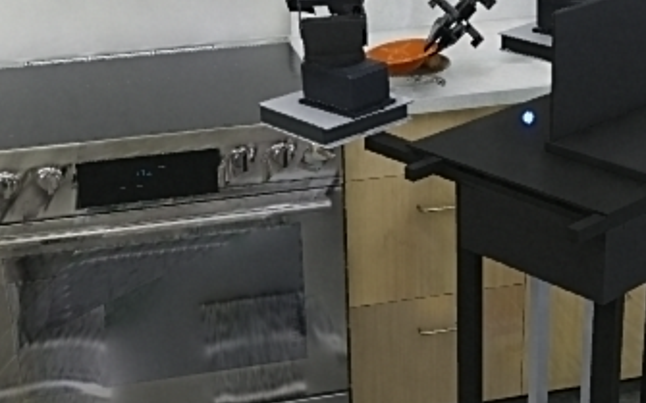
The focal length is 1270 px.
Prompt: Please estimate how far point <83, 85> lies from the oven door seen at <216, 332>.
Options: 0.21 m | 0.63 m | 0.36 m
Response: 0.63 m

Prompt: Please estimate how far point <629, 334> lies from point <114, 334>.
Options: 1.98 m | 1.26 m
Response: 1.26 m

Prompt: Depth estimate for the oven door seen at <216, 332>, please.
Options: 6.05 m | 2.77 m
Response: 2.77 m

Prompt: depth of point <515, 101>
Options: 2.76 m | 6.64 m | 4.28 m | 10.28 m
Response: 2.76 m

